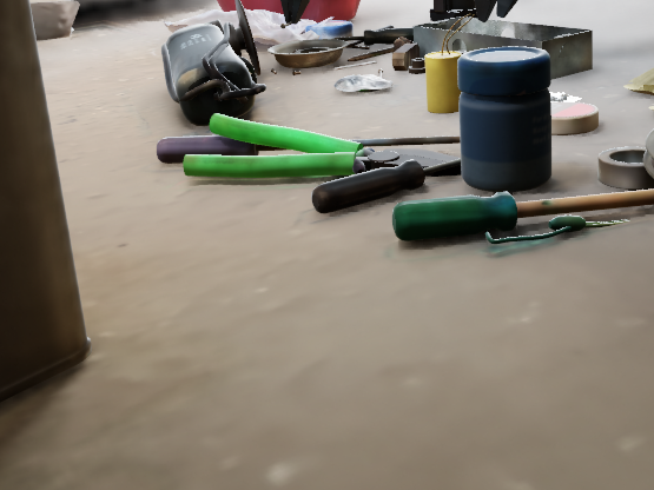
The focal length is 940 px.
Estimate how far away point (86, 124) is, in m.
1.006
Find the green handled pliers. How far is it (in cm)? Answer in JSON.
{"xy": [327, 152], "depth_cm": 77.1}
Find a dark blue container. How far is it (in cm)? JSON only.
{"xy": [487, 136], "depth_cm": 67.1}
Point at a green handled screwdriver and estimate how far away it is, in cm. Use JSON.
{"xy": [502, 205], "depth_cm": 60.3}
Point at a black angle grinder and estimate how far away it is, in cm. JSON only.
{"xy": [212, 59], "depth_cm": 93.9}
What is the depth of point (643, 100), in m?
0.904
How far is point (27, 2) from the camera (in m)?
0.442
